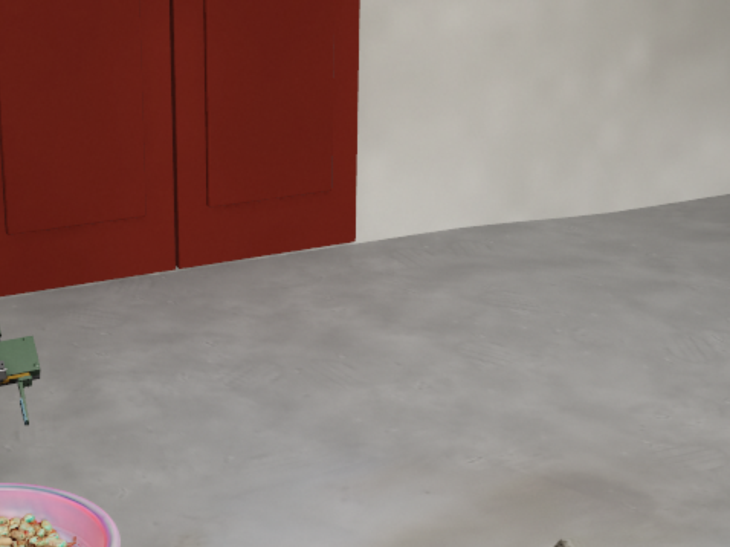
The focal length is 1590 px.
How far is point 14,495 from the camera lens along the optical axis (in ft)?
8.068

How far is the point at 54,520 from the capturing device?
244.6 cm

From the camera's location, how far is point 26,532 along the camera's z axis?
2426mm

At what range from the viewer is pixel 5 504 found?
2462 millimetres

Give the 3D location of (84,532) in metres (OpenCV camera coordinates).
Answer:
(-0.426, 0.394, 2.404)

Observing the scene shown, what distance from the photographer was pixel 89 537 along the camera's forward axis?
239.4 centimetres

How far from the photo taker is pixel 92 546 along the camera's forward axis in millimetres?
2384

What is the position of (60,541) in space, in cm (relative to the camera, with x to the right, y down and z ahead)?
(-46.6, 41.0, 241.6)

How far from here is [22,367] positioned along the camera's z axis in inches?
116.42

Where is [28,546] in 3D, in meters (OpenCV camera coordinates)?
(-0.516, 0.418, 2.420)

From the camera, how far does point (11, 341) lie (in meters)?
2.975

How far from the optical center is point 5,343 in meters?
2.971
